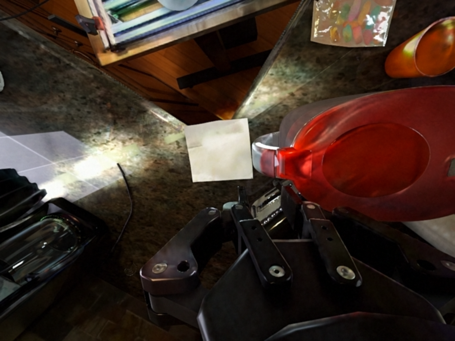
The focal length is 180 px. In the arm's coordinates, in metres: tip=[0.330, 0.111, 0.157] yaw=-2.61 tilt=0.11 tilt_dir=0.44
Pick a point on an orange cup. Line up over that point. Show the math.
Orange cup: pixel (438, 52)
Spot straight below the gripper: (259, 171)
Offset right in the image ~ 0.315 m
Offset up in the image ~ 0.166 m
Image right, in the arm's axes = (cos(yaw), sin(yaw)) = (cos(-2.61), sin(-2.61)) = (-0.862, -0.507)
Image up, in the arm's axes = (-sin(yaw), cos(yaw)) = (0.507, -0.862)
Move = offset right * image right + offset up * image up = 0.315 * (-0.862, -0.507) + 0.166 * (0.507, -0.862) = (-0.187, -0.303) m
New position = tip + move = (0.330, 0.111) + (-0.187, -0.303) = (0.143, -0.192) m
Length of the move = sqrt((-0.187)**2 + (-0.303)**2) = 0.356 m
Lined up before moving (within 0.02 m)? 0.356 >= 0.02, so no
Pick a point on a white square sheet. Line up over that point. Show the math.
White square sheet: pixel (217, 149)
Spot straight below the gripper: (259, 171)
Offset right in the image ~ -0.097 m
Offset up in the image ~ -0.013 m (as if seen from straight overhead; perspective puts the point's pixel above the landing spot)
Image right, in the arm's axes = (cos(yaw), sin(yaw)) = (cos(-2.61), sin(-2.61)) = (-0.862, -0.507)
Image up, in the arm's axes = (-sin(yaw), cos(yaw)) = (0.507, -0.862)
Move = offset right * image right + offset up * image up = -0.097 * (-0.862, -0.507) + (-0.013) * (0.507, -0.862) = (0.077, 0.060) m
New position = tip + move = (0.330, 0.111) + (0.077, 0.060) = (0.407, 0.171) m
Length of the move = sqrt(0.077**2 + 0.060**2) = 0.098 m
Lined up before moving (within 0.02 m)? 0.098 >= 0.02, so no
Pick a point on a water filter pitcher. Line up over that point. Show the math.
Water filter pitcher: pixel (268, 151)
Spot straight below the gripper: (259, 171)
Offset right in the image ~ 0.009 m
Offset up in the image ~ 0.032 m
Image right, in the arm's axes = (cos(yaw), sin(yaw)) = (cos(-2.61), sin(-2.61)) = (-0.862, -0.507)
Image up, in the arm's axes = (-sin(yaw), cos(yaw)) = (0.507, -0.862)
Move = offset right * image right + offset up * image up = 0.009 * (-0.862, -0.507) + 0.032 * (0.507, -0.862) = (0.008, -0.032) m
New position = tip + move = (0.330, 0.111) + (0.008, -0.032) = (0.338, 0.079) m
Length of the move = sqrt(0.008**2 + (-0.032)**2) = 0.033 m
Lined up before moving (within 0.02 m)? 0.033 >= 0.02, so no
